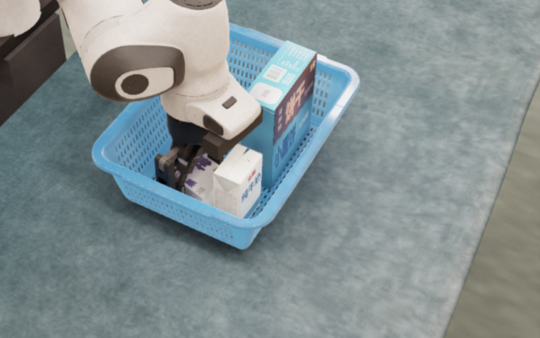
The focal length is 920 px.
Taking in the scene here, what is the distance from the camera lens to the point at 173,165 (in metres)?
1.207

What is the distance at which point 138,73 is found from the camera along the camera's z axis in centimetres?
105.3

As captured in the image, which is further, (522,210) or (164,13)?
(522,210)

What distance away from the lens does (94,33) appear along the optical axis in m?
1.064

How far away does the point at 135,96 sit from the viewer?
1078 mm

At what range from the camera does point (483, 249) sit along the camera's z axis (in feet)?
7.201

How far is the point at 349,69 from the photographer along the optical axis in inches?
53.79

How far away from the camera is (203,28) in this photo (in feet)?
3.477

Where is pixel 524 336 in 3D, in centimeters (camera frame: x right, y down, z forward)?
(56.2, 37.0, 203.9)

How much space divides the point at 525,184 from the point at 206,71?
4.719ft

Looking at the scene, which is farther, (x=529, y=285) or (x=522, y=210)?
(x=522, y=210)

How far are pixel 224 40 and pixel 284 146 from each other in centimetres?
26.2

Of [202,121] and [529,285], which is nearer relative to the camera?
[202,121]

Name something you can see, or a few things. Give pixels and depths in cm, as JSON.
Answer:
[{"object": "blue basket", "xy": [131, 182], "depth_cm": 120.3}]

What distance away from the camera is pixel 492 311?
2.079 metres

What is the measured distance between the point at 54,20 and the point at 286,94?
548 mm

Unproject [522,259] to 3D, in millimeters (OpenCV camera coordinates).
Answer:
(597, 213, 2181)

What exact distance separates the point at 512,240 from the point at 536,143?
34.6 centimetres
